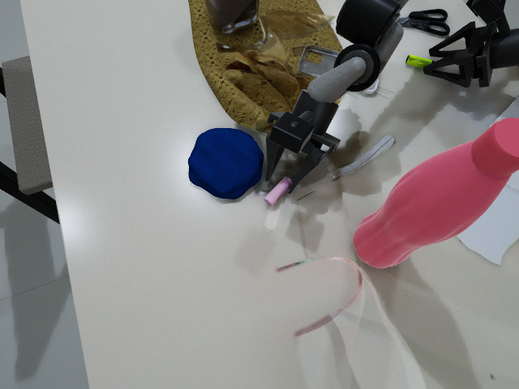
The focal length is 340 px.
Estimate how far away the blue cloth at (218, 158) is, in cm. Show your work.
True size ≈ 11.9 cm
Edges: (193, 148), (261, 177)
Apparent size = √((261 − 193)² + (177 − 148)²) = 74 px
Distance from the camera = focal length × true size / apparent size = 340 × 11.9 / 74 = 54.7 cm
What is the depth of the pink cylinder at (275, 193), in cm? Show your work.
True size ≈ 5.2 cm
Edges: (266, 203), (290, 179)
Apparent size = √((290 − 266)² + (203 − 179)²) = 34 px
Distance from the camera = focal length × true size / apparent size = 340 × 5.2 / 34 = 52.0 cm
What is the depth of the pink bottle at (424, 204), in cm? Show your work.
True size ≈ 7.4 cm
Edges: (400, 178), (454, 236)
Apparent size = √((454 − 400)² + (236 − 178)²) = 79 px
Distance from the camera = focal length × true size / apparent size = 340 × 7.4 / 79 = 31.8 cm
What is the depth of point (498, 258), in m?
0.510
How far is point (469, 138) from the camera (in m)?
0.592
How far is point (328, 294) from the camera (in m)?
0.486
